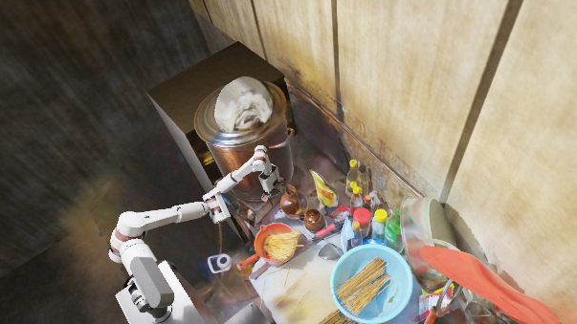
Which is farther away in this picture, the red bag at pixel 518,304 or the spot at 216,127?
the spot at 216,127

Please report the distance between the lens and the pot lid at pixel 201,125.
1.58 m

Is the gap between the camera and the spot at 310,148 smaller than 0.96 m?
nope

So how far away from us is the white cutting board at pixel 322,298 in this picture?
1.54 m

